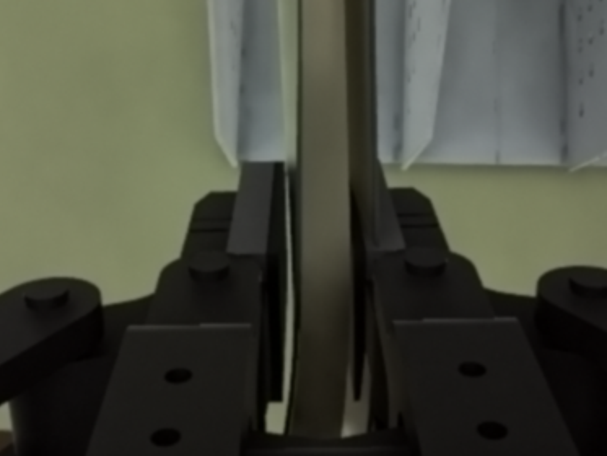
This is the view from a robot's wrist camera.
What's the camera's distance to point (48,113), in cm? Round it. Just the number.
50
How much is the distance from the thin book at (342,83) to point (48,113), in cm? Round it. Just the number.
39
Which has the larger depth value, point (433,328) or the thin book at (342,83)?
thin book at (342,83)
